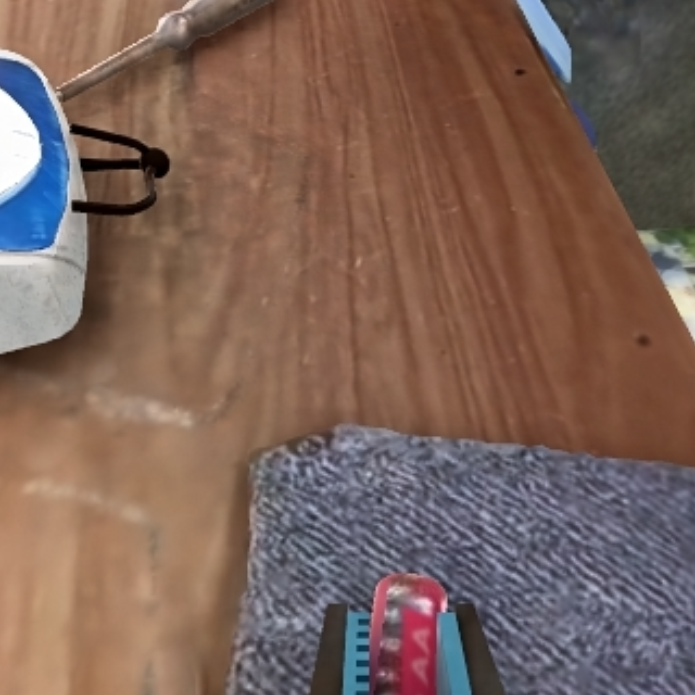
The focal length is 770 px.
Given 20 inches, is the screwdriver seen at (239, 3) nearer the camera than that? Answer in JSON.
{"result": true}

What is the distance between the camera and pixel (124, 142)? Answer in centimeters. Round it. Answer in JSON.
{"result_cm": 24}

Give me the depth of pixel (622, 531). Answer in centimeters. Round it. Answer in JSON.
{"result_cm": 17}

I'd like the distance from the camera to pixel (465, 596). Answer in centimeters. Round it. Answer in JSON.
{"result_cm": 17}

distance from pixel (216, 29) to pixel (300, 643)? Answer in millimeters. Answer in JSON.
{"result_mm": 248}

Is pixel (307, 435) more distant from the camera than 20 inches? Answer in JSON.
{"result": false}

